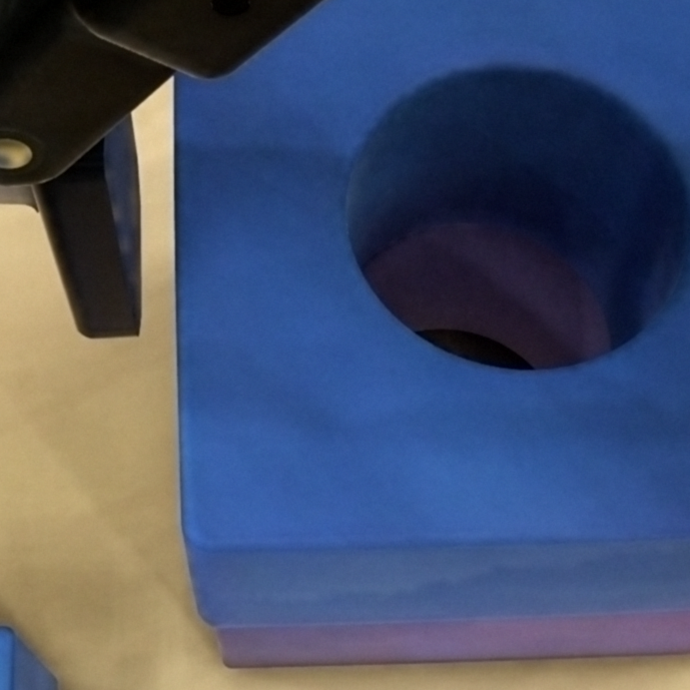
[request] what depth is pixel <323, 126> at
I need it in mm. Use a full sentence.
[reply] Pixel <323, 126> appears at a camera distance of 153 millimeters.
[request] At what distance from the camera does pixel <374, 110> appear? I need it in mm. Use a full sentence.
[reply] In this image, the depth of pixel <374, 110> is roughly 154 millimeters.
[request] How far off is pixel <370, 363> from whoever took this picture? I need it in mm. Use a full sentence.
[reply] Pixel <370, 363> is at a depth of 141 millimeters.
[request] Which one's further back, pixel <210, 164> or pixel <371, 645>? Use a full sentence.
[reply] In this photo, of pixel <210, 164> and pixel <371, 645>, the more distant one is pixel <371, 645>.
[request] Along the viewing direction, how far away is pixel <532, 501>? I need it in mm. Use a full sentence.
[reply] Pixel <532, 501> has a depth from the camera of 136 millimeters.
[request] Check whether the distance from the camera to pixel <617, 57> is below 240 millimeters. (Y/N)
[reply] Y
[request] Give an estimate of the distance between pixel <323, 126> and pixel <617, 57>. I need it in mm. Tell me briefly.
[reply] Straight-line distance, pixel <323, 126> to pixel <617, 57>: 36 millimeters.
